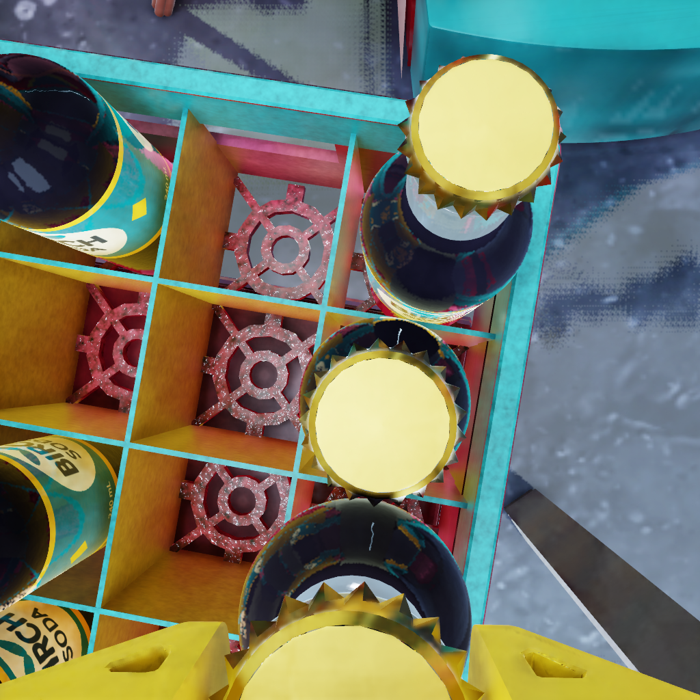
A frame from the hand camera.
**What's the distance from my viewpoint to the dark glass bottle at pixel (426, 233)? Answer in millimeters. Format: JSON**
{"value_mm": 174}

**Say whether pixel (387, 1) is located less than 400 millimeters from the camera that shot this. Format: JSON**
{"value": false}

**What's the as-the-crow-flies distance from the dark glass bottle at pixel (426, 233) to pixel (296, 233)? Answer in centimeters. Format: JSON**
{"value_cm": 18}

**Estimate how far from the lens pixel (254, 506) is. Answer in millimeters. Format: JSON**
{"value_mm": 347}

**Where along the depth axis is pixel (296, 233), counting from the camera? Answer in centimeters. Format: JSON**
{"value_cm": 34}

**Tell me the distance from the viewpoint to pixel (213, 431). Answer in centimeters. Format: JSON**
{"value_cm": 33}

